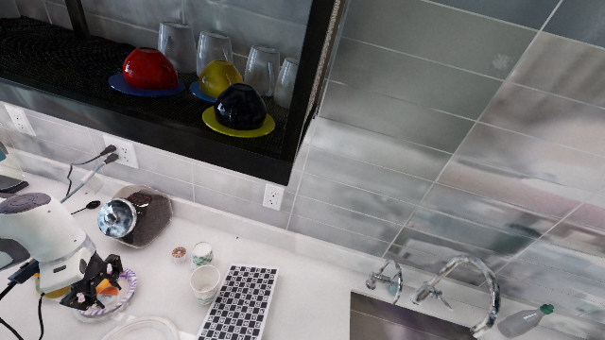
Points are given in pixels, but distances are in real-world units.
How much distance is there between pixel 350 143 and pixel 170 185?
73.3 centimetres

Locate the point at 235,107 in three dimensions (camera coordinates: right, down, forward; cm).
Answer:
(-10.8, -10.2, 38.7)

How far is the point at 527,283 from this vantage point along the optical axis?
0.903 metres

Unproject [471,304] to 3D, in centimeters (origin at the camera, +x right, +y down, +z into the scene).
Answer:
(70.8, 56.5, 100.1)

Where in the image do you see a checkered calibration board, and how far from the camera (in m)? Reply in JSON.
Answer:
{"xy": [245, 309], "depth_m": 0.765}

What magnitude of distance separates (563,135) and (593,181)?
186 mm

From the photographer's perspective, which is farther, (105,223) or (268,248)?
(268,248)

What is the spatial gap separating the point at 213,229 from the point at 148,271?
267 millimetres

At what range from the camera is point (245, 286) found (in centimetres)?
83.0

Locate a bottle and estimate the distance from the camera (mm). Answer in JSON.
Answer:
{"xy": [531, 317], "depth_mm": 843}

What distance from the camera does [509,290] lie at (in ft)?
3.088

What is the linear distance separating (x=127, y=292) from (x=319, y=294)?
25.47 inches

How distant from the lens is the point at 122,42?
2.218 feet

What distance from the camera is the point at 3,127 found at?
95.3cm

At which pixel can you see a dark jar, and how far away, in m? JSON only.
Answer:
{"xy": [154, 207], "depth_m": 0.875}

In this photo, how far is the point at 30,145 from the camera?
3.232ft

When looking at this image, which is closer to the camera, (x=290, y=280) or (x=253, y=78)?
(x=253, y=78)

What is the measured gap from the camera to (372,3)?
1.721ft

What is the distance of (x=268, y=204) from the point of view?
913 mm

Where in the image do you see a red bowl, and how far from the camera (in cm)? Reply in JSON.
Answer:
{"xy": [141, 65], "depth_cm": 44.5}

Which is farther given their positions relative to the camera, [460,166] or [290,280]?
[290,280]
